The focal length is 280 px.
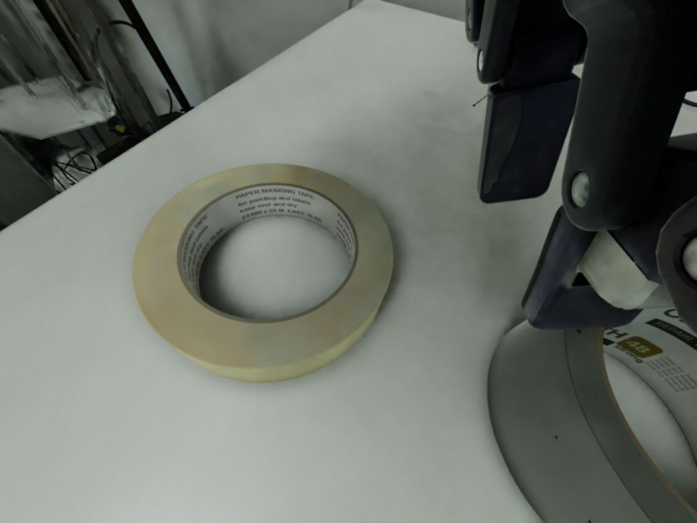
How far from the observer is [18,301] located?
12.8 cm

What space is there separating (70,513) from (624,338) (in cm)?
22.9

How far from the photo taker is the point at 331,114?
24.7 cm

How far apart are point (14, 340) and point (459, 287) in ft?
0.684

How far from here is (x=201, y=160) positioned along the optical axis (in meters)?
0.195

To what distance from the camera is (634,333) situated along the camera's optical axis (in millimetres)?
128

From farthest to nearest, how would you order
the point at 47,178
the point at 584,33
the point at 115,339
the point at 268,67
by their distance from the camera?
the point at 47,178
the point at 268,67
the point at 115,339
the point at 584,33

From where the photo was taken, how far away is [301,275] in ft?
0.497

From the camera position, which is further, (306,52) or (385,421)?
(306,52)

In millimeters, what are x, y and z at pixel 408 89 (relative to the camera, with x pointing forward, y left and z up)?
(290, -61, 177)

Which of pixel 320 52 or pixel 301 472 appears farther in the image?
pixel 320 52

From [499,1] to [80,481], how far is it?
18.5 cm

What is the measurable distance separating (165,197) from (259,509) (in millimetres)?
168

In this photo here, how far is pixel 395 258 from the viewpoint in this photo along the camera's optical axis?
0.165 m

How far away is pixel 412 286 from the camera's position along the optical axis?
155mm

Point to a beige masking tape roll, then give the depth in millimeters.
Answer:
(255,191), 154 millimeters

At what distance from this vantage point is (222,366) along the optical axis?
99 millimetres

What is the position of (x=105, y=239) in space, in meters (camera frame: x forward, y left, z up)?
(0.151, 0.131, 0.012)
